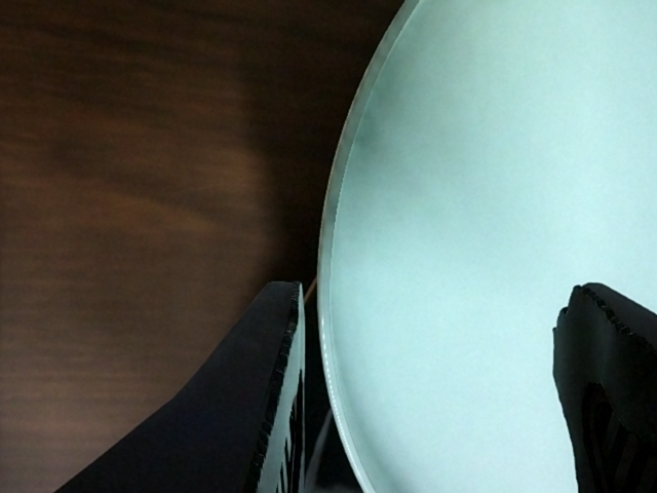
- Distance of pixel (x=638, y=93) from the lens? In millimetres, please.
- 185mm
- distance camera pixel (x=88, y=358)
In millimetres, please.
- 178mm
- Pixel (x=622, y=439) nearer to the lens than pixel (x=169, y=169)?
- yes
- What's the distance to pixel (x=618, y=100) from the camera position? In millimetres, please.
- 183mm
